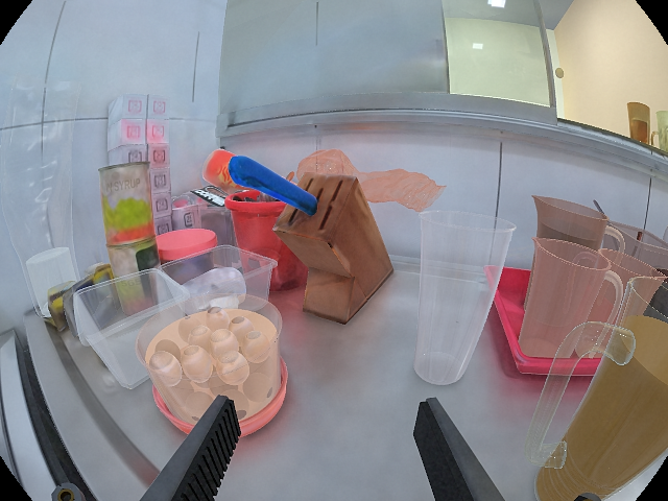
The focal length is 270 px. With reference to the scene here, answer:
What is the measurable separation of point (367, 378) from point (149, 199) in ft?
1.20

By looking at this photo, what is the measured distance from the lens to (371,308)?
1.272ft

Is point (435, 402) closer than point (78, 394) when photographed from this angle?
Yes

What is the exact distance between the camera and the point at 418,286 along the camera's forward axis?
45.7cm

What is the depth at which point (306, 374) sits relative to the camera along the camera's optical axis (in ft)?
0.84

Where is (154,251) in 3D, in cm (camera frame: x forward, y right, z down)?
(34.1, -26.6, 0.1)

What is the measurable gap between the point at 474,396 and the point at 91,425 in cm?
35.5

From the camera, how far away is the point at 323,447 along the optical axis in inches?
6.74

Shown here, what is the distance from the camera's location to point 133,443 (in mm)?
141

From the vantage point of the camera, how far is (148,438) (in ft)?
0.49

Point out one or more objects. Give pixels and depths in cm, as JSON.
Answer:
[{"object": "small carton", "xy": [126, 108], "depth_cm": 34.9}, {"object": "clear box", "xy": [98, 307], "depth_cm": 25.6}, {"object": "clear plastic cup", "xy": [463, 246], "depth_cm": 18.0}, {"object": "blue handled knife", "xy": [261, 176], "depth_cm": 21.8}, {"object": "wooden knife block", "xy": [352, 238], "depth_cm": 31.7}]

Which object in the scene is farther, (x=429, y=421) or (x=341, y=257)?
(x=341, y=257)

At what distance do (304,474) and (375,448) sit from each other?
0.06m

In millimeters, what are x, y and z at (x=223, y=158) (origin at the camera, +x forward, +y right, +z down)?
(601, -271, -228)

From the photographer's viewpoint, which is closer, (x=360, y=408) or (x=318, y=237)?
(x=360, y=408)

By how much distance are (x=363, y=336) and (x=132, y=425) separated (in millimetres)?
276

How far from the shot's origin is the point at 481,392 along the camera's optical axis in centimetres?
21.3

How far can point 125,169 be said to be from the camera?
0.27 meters
